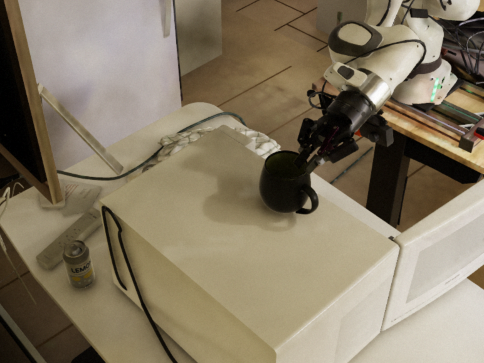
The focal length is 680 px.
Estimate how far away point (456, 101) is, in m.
2.129
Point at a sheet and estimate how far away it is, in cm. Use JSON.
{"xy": [83, 195], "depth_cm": 195.4}
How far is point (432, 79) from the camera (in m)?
2.017
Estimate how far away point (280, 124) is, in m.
3.300
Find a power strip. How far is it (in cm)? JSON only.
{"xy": [80, 229], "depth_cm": 182.1}
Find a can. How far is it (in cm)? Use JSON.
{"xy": [84, 272], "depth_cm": 166.5}
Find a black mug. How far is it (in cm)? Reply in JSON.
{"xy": [279, 182], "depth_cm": 134.7}
